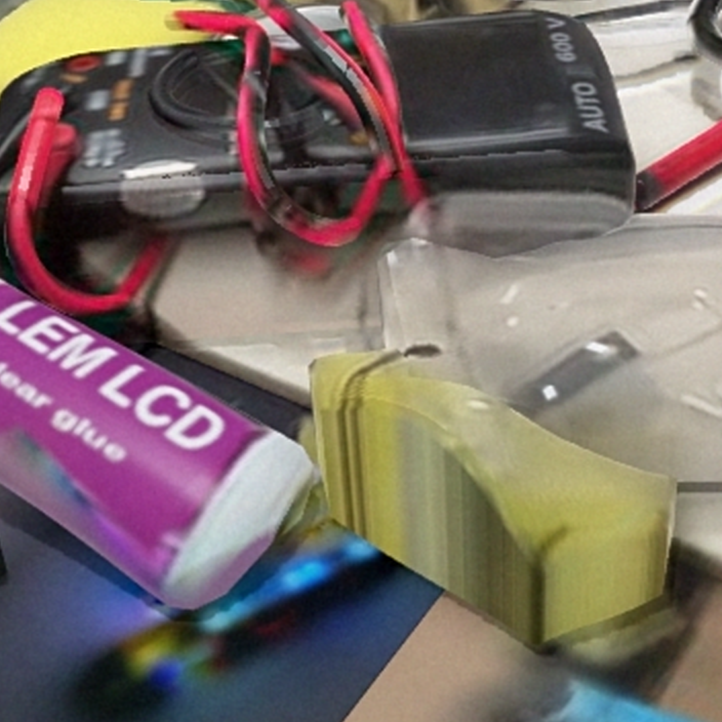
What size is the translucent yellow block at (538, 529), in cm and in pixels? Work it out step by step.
True size ≈ 5.6 cm
Edge pixels: (314, 424), (662, 588)
Apparent size = √((662 - 314)² + (588 - 424)²) = 385 px
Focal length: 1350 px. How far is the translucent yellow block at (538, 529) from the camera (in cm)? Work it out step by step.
Depth = focal length · true size / apparent size = 1350 · 5.6 / 385 = 19.6 cm
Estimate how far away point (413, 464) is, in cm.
19.2
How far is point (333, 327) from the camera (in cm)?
25.6
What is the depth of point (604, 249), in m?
0.242
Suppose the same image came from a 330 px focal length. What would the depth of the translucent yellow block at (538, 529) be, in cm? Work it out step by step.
Depth = focal length · true size / apparent size = 330 · 5.6 / 385 = 4.8 cm
